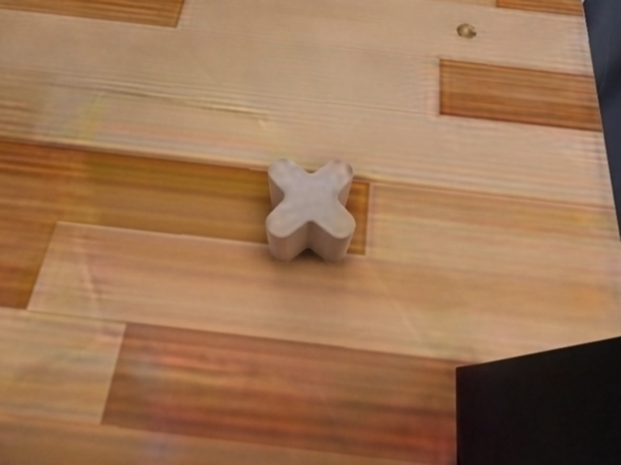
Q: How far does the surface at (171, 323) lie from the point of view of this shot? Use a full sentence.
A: The surface at (171, 323) sits 135 mm from the camera.
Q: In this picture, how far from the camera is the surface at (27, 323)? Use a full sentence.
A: The z-distance from the camera to the surface at (27, 323) is 133 mm.
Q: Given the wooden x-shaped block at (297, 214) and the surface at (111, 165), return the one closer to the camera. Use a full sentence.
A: Between the surface at (111, 165) and the wooden x-shaped block at (297, 214), the nearer to the camera turns out to be the wooden x-shaped block at (297, 214).
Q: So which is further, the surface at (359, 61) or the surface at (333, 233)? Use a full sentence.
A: Between the surface at (359, 61) and the surface at (333, 233), the more distant from the lens is the surface at (359, 61).
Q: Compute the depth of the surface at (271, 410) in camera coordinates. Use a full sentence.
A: The range from the camera to the surface at (271, 410) is 126 mm.
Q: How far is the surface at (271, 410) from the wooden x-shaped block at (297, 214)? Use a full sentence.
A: The surface at (271, 410) and the wooden x-shaped block at (297, 214) sit about 59 mm from each other.
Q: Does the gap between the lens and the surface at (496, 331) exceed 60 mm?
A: Yes.
